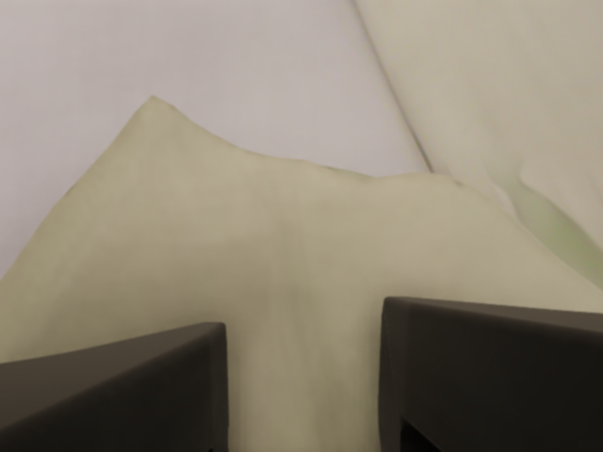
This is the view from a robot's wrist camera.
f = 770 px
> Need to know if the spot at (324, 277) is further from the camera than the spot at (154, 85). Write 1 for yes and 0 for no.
0
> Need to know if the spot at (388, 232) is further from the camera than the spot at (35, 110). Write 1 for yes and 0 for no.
0
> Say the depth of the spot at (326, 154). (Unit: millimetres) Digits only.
396
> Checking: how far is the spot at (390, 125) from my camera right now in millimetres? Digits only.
404
